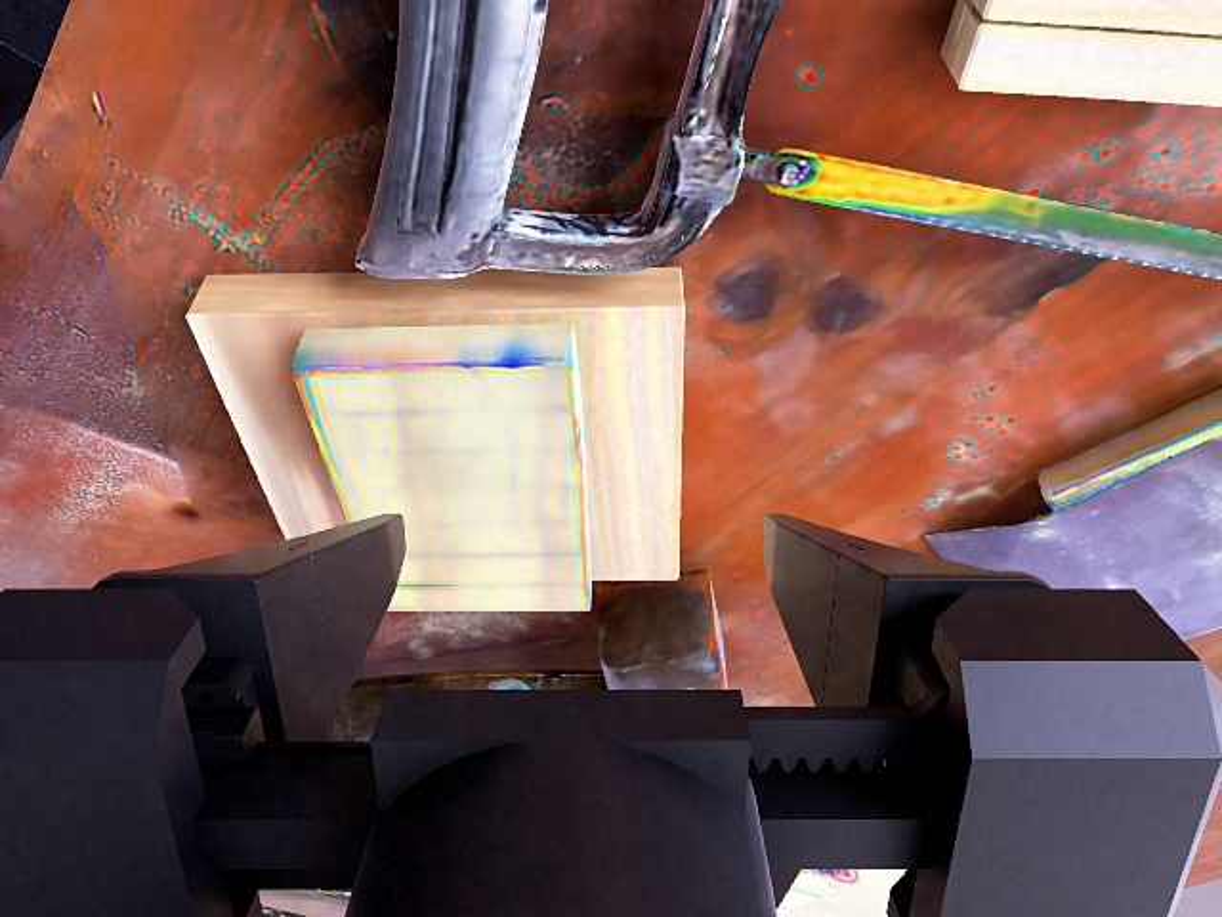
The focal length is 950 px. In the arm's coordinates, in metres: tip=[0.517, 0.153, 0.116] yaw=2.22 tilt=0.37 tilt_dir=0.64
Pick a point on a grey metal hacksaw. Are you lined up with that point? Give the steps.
Grey metal hacksaw: at (440, 123)
Where the gripper would land: (588, 364)
Gap right in the picture ~ -0.031 m
Gap up in the picture ~ 0.074 m
Picture right, in the arm's axes = (cos(yaw), sin(yaw)) = (cos(2.22), sin(2.22)) = (-0.605, 0.797)
Picture up, in the arm's axes = (-sin(yaw), cos(yaw)) = (-0.797, -0.605)
Move = gap right * picture right + gap up * picture up = -0.031 * (-0.605, 0.797) + 0.074 * (-0.797, -0.605) = (-0.040, -0.069) m
Goal = tip + move = (0.517, 0.153) + (-0.040, -0.069) = (0.477, 0.084) m
Distance to move = sqrt((-0.040)**2 + (-0.069)**2) = 0.080 m
Lined up (within 0.02 m)? 0.080 >= 0.02, so no
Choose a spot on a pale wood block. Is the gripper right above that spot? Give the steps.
Pale wood block: at (1083, 470)
Where the gripper would land: (588, 364)
Gap right in the picture ~ 0.164 m
Gap up in the picture ~ -0.057 m
Picture right, in the arm's axes = (cos(yaw), sin(yaw)) = (cos(2.22), sin(2.22)) = (-0.605, 0.797)
Picture up, in the arm's axes = (-sin(yaw), cos(yaw)) = (-0.797, -0.605)
Move = gap right * picture right + gap up * picture up = 0.164 * (-0.605, 0.797) + (-0.057) * (-0.797, -0.605) = (-0.054, 0.165) m
Goal = tip + move = (0.517, 0.153) + (-0.054, 0.165) = (0.463, 0.318) m
Distance to move = sqrt((-0.054)**2 + 0.165**2) = 0.174 m
Lined up (within 0.02 m)? 0.174 >= 0.02, so no
